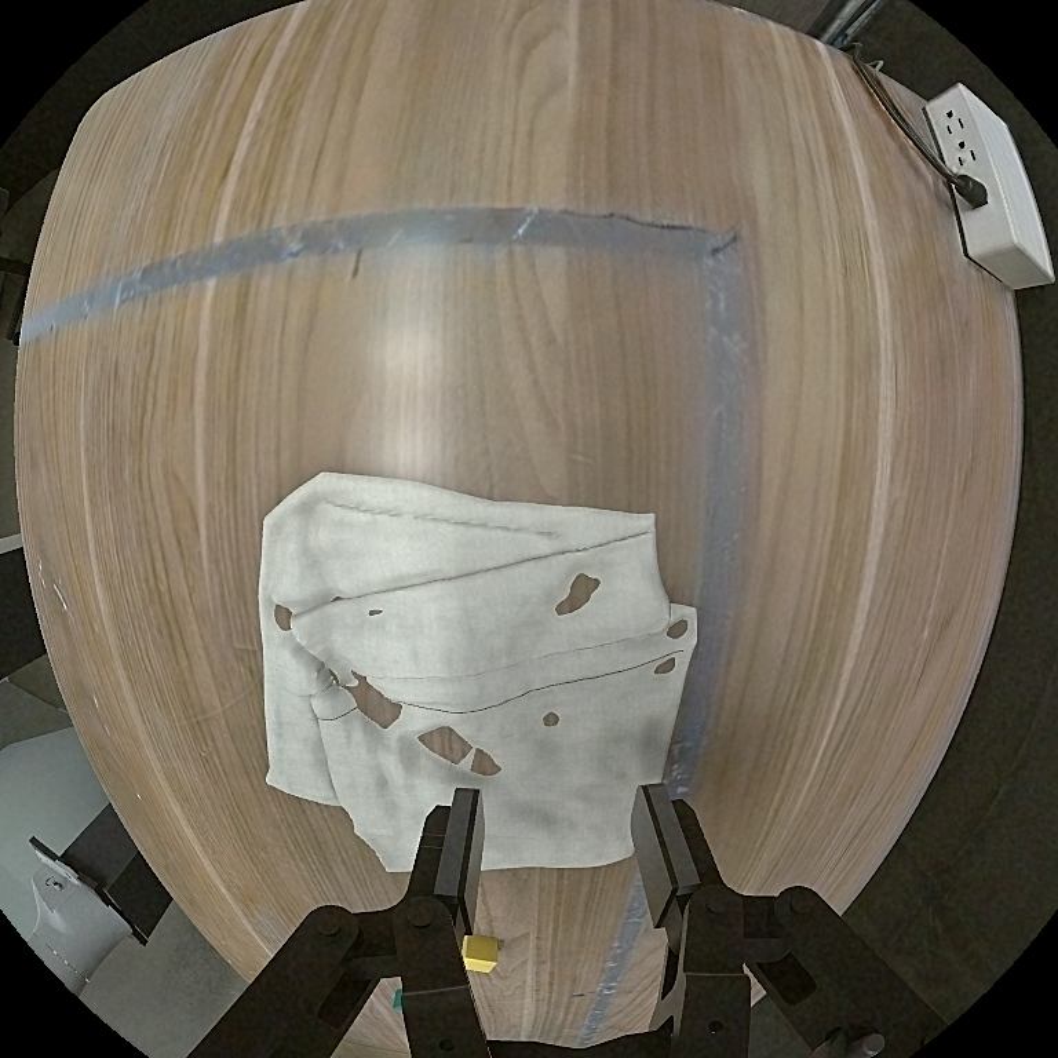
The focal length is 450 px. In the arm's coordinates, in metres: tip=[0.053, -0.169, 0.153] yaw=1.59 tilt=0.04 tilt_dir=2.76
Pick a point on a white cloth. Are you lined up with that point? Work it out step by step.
White cloth: pixel (484, 599)
Where the gripper would land: (544, 671)
Offset right in the picture ≈ -0.025 m
Offset up in the picture ≈ 0.034 m
Picture right, in the arm's axes = (cos(yaw), sin(yaw)) = (cos(1.59), sin(1.59)) = (-0.019, 1.000)
Picture up, in the arm's axes = (-sin(yaw), cos(yaw)) = (-1.000, -0.019)
Move = offset right × picture right + offset up × picture up = -0.025 × (-0.019, 1.000) + 0.034 × (-1.000, -0.019) = (-0.034, -0.026) m
Target = tip + move = (0.053, -0.169) + (-0.034, -0.026) = (0.019, -0.195) m
Distance to move = √((-0.034)² + (-0.026)²) = 0.043 m
Lined up (within 0.02 m)? 0.043 ≥ 0.02, so no
